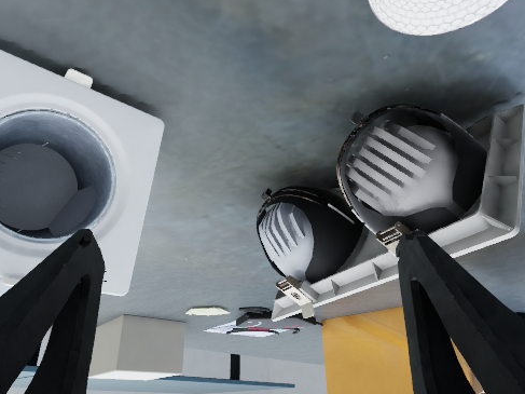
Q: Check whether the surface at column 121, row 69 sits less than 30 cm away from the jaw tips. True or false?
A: true
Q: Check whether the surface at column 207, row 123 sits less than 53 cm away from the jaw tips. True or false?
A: true
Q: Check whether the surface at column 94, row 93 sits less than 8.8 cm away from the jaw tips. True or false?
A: false
